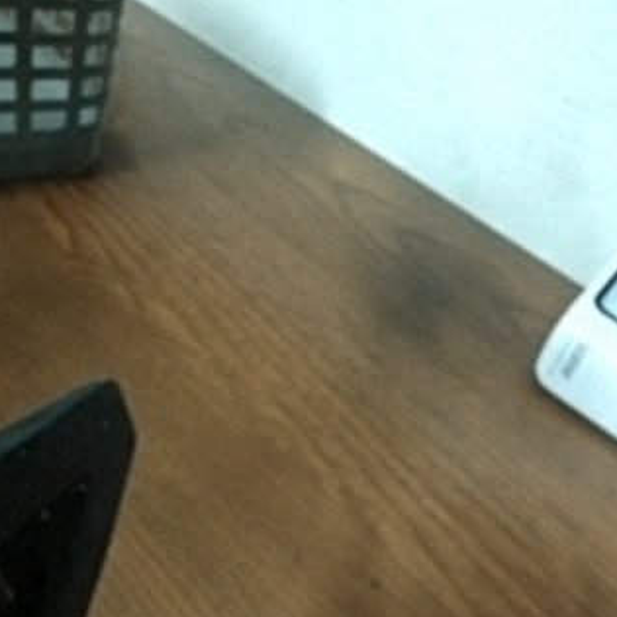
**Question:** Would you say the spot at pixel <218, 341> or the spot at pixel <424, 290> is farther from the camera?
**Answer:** the spot at pixel <424, 290>

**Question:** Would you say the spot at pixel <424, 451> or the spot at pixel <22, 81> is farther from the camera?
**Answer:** the spot at pixel <22, 81>

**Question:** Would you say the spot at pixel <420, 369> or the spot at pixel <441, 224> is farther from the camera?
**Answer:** the spot at pixel <441, 224>

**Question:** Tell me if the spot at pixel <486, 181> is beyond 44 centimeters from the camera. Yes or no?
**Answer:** yes

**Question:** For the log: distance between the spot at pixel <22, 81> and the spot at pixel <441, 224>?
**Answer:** around 35.4 centimeters

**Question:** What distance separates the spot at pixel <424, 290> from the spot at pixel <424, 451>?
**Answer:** around 16.7 centimeters

